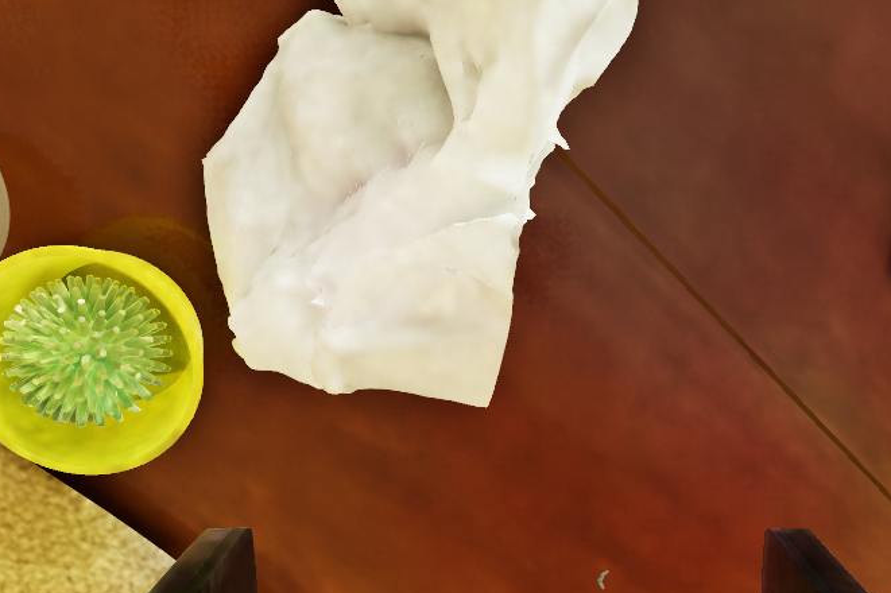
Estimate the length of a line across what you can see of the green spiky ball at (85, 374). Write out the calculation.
Physical size ≈ 3.5 cm
Edge pixels: (85, 287), (85, 425)
Size in the image = 425 - 287 = 138 px
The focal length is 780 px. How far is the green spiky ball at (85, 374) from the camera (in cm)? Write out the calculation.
Distance = focal length × physical size / size in the image = 780 × 3.5 / 138 = 19.8 cm
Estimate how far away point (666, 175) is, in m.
0.230
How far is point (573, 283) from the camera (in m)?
0.236
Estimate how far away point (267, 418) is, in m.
0.237
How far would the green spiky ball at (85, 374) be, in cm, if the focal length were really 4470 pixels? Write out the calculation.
Distance = focal length × physical size / size in the image = 4470 × 3.5 / 138 = 113.4 cm
